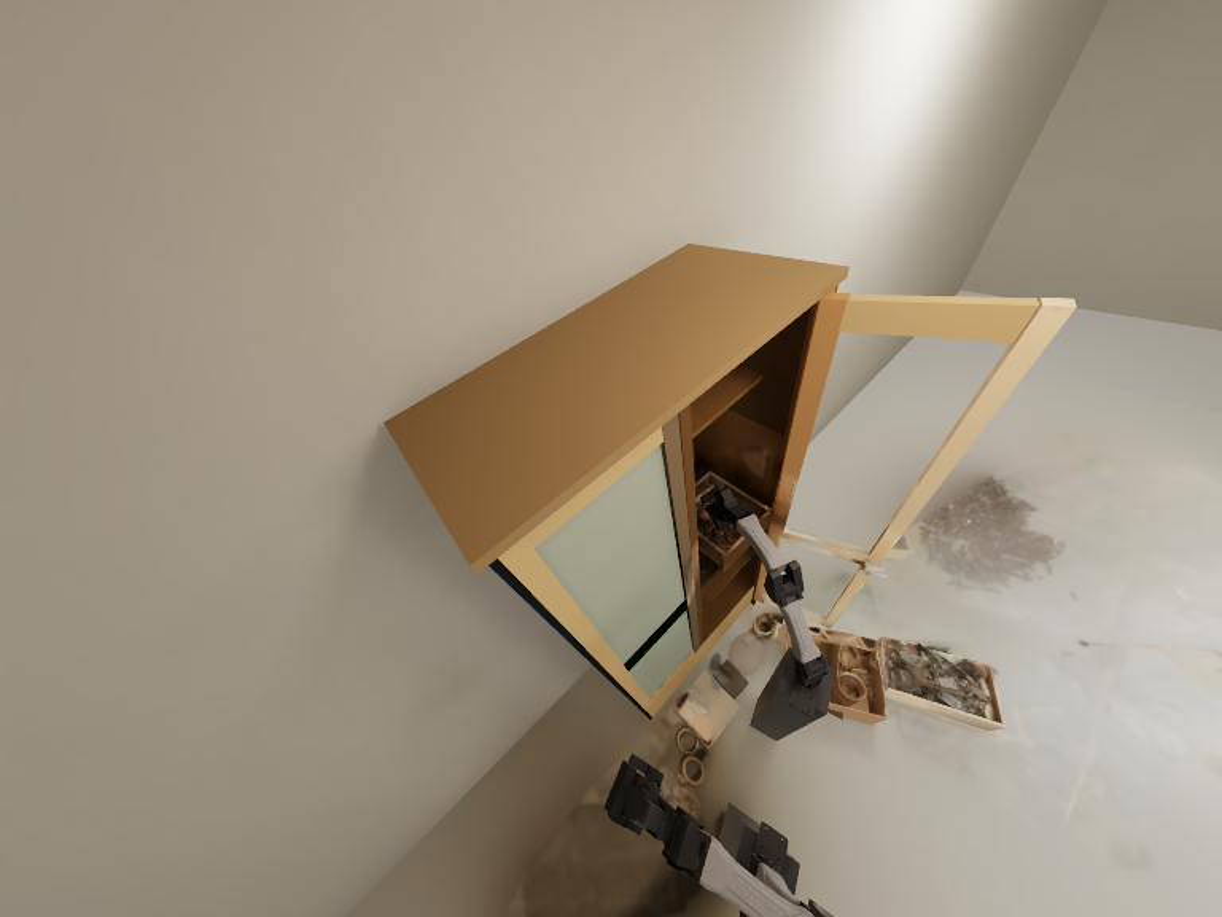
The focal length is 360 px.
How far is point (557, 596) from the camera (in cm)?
73.7
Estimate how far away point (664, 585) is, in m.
1.15
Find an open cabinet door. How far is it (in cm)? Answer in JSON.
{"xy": [863, 468], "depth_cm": 108.9}
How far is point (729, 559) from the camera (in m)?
1.40
